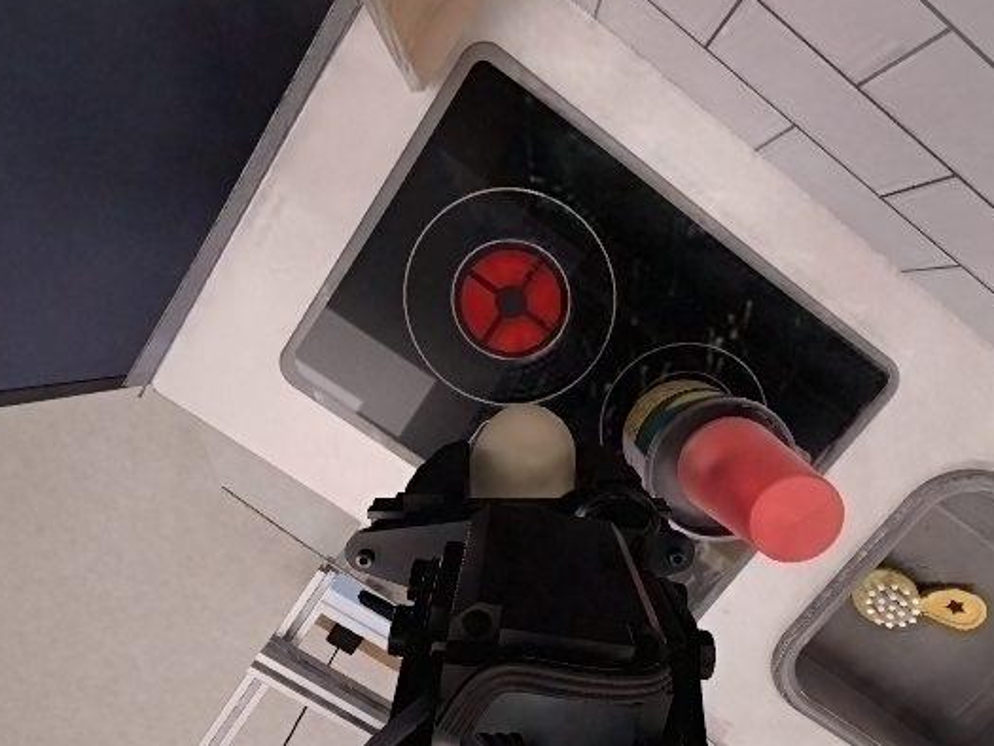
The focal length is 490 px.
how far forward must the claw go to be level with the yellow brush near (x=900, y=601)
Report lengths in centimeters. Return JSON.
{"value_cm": 10.0}
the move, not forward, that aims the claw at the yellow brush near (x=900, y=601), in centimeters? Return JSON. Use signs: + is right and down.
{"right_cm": 25.9, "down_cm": 13.3}
